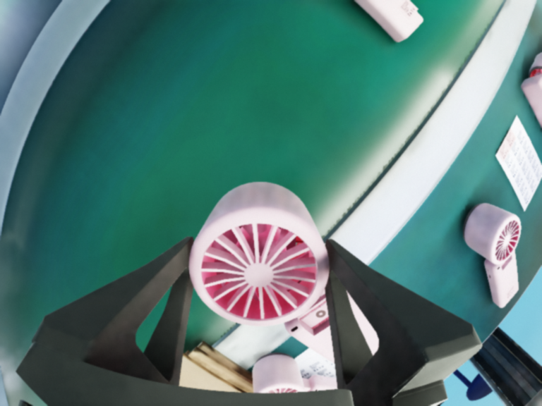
I want to know the distance between the gripper fingertips and the white belt side rail at (372, 225). A rough figure will do. 7 inches.
In the approach direction, what's the distance between the fingertips and the white label sheet at (529, 177)? A rough figure will do. 5 inches.
Should the TCP slide left or right to align with the brown board at (200, 354)? Left.
Approach-axis distance from fingertips to the brown board at (200, 354), please. A rough figure will do. 2 inches.
How far left or right of the fingertips is the white label sheet at (529, 177)? A rough figure will do. Right by 15 inches.
